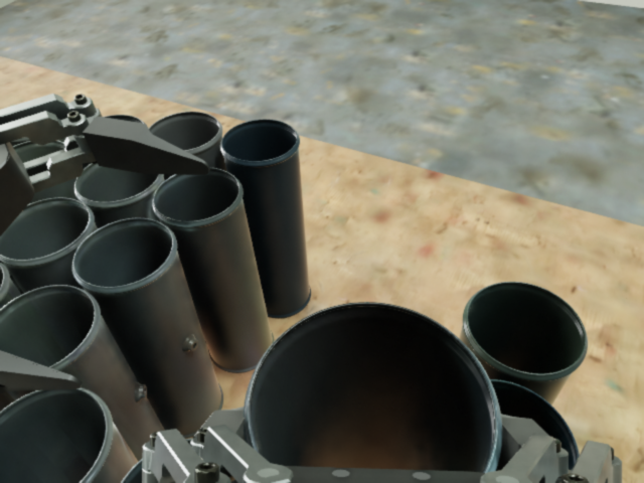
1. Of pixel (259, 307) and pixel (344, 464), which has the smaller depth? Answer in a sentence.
From the camera's viewpoint, the closer of pixel (259, 307) and pixel (344, 464) is pixel (344, 464).
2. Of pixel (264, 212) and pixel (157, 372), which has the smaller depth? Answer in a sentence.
From the camera's viewpoint, the closer of pixel (264, 212) and pixel (157, 372) is pixel (157, 372).
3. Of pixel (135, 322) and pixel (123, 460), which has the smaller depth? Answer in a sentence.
From the camera's viewpoint, the closer of pixel (135, 322) and pixel (123, 460) is pixel (123, 460).
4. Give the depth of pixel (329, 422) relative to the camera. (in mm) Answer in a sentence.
The camera is separated from pixel (329, 422) by 271 mm.
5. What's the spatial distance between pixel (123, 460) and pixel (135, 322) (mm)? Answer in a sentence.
Pixel (123, 460) and pixel (135, 322) sit about 127 mm from each other.
